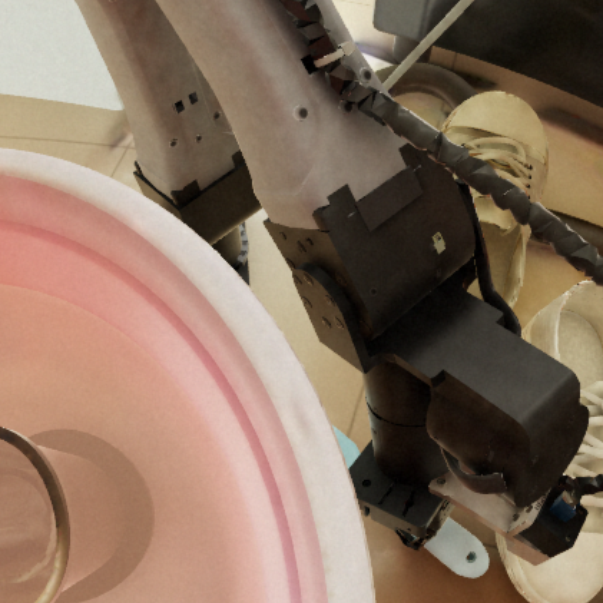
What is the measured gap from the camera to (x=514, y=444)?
0.24 meters

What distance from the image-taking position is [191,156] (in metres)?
0.37

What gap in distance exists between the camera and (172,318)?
0.496 feet

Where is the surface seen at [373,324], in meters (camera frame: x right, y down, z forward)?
(0.030, 0.009, 0.251)

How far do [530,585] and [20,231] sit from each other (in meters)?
0.41

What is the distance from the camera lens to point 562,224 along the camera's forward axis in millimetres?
188

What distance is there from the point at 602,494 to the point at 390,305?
27.6cm

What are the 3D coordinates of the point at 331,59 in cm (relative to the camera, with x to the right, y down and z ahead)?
(1.1, -8.7, 20.4)

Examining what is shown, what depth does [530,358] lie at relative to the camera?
9.72 inches

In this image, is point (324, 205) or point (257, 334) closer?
point (257, 334)

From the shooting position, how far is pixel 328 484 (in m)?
0.12

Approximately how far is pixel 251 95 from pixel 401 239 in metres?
0.08

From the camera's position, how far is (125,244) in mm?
146

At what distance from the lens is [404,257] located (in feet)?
0.82

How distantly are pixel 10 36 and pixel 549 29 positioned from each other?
0.52m

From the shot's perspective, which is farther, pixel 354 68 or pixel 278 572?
pixel 354 68
